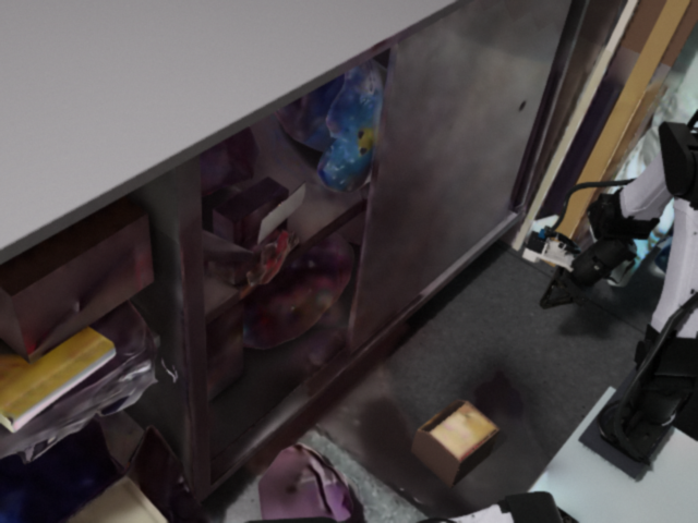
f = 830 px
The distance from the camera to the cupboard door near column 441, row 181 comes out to 5 feet.
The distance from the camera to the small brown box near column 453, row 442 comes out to 5 feet.
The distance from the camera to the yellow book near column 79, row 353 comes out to 3 feet.
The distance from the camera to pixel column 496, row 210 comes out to 6 feet.
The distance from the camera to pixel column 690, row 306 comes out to 4 feet.
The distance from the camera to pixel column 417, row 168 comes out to 4 feet.
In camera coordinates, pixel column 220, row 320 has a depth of 4 feet.
